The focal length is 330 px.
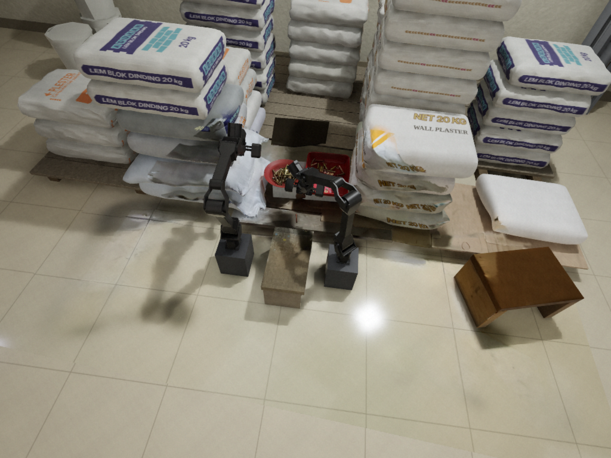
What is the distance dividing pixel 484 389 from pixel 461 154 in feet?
3.260

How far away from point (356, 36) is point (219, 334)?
1962 mm

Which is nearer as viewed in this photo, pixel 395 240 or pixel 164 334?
pixel 164 334

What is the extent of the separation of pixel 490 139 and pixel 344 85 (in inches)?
41.94

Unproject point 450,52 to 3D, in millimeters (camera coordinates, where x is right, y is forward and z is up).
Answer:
(629, 1421, 767)

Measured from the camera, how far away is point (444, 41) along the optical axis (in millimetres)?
1373

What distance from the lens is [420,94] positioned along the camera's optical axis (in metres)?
1.563

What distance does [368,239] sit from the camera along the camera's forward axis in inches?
68.29

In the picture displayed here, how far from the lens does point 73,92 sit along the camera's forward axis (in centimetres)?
173.8

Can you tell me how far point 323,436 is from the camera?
4.095 ft

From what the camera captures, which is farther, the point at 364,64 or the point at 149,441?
the point at 364,64

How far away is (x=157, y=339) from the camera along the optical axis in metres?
1.435

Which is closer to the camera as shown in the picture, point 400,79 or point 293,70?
point 400,79

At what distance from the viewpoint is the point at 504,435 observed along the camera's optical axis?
4.189ft

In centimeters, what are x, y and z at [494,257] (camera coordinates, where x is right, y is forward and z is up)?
(87.2, 150.4, -13.0)

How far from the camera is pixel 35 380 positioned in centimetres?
131.7

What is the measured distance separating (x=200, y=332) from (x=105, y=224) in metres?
0.856
